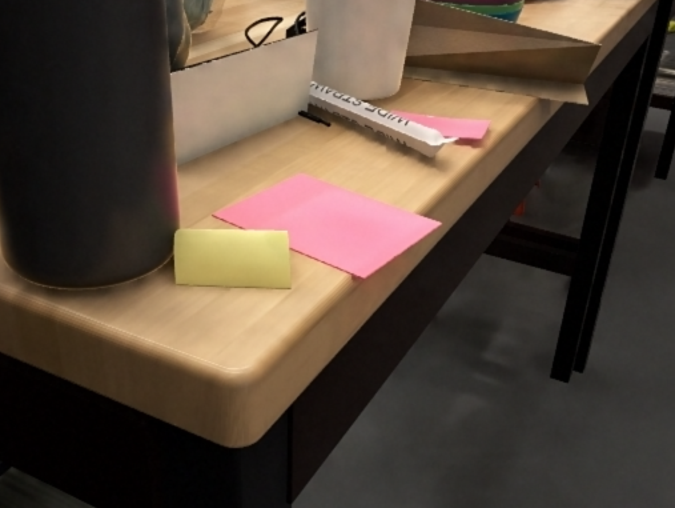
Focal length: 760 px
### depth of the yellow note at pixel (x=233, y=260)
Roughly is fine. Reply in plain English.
About 14 inches from the camera.

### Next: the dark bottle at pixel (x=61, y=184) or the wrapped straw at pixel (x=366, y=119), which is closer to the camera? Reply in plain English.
Closer: the dark bottle

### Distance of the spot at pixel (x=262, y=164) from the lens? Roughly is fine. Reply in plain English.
It's roughly 19 inches from the lens.

